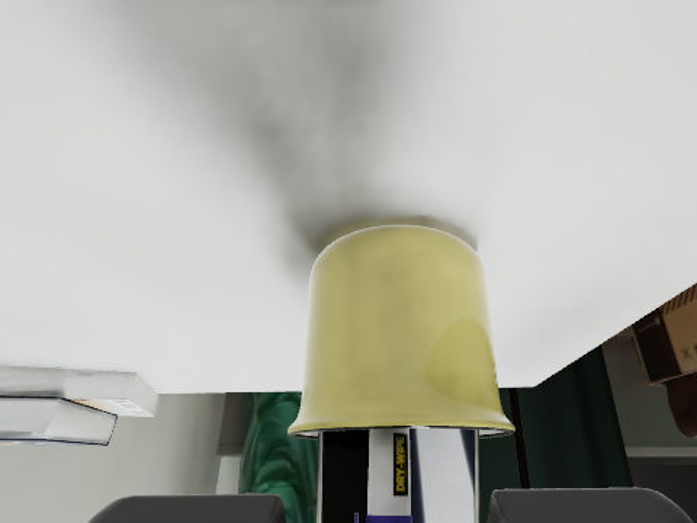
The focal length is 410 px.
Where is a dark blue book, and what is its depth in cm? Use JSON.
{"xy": [16, 422], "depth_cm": 43.8}
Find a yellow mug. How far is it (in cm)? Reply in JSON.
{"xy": [402, 288], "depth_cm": 16.3}
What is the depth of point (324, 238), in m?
0.202
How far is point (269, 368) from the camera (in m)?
0.480
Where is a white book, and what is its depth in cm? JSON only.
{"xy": [41, 381], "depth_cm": 46.1}
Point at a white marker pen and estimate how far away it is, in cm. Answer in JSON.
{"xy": [388, 500], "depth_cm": 13.9}
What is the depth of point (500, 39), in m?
0.107
